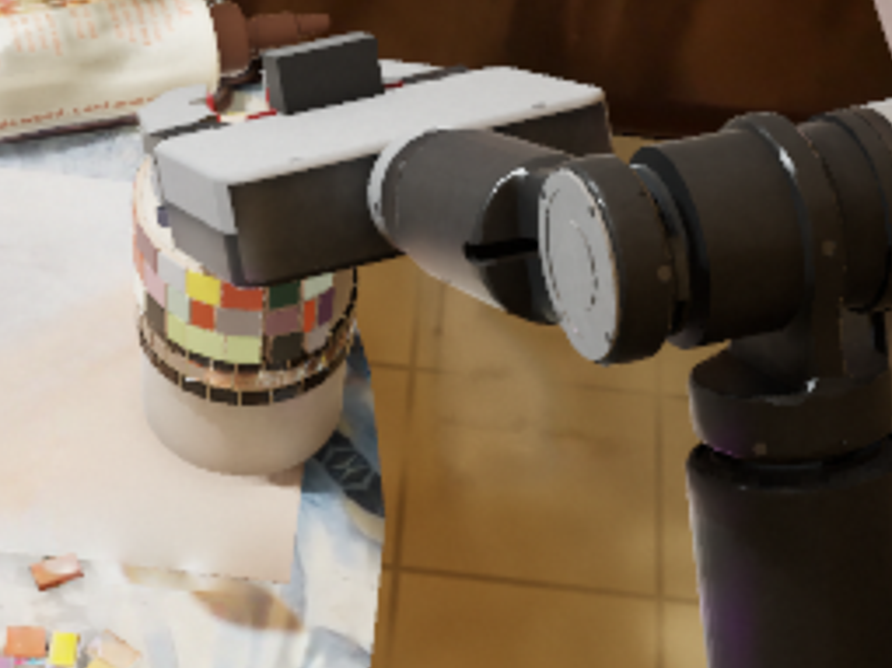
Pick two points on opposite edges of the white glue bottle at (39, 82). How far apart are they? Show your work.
True span ≈ 6.1 cm
Edge pixels: (28, 14), (47, 129)
Span in pixels = √((47 − 28)² + (129 − 14)²) = 117 px
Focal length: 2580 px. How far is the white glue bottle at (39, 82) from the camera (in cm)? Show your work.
Depth = focal length × true span / span in pixels = 2580 × 6.1 / 117 = 134.5 cm
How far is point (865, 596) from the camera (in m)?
0.73
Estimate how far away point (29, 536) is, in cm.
119.1
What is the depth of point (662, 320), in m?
0.71
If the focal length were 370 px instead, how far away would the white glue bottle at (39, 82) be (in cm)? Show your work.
Depth = focal length × true span / span in pixels = 370 × 6.1 / 117 = 19.3 cm
